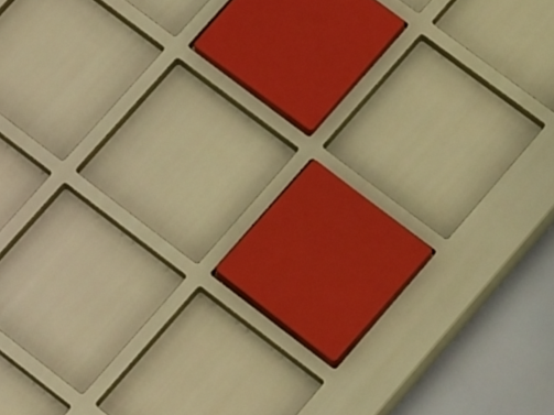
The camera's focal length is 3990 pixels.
<question>Where along the depth axis is the spot at [23, 242], counting from the camera? Measure in centimeters.</question>
<answer>66.6</answer>
<question>Where along the depth axis is the spot at [540, 314], counting from the camera? Measure in centimeters.</question>
<answer>66.5</answer>
<question>Where along the depth axis is the red square tile at [333, 240], counting from the camera? Measure in centimeters.</question>
<answer>66.0</answer>
<question>Where along the depth axis is the spot at [265, 290], counting from the camera? Measure in centimeters.</question>
<answer>65.7</answer>
<question>Where along the depth axis is the spot at [303, 119], counting from the camera? Measure in centimeters.</question>
<answer>66.9</answer>
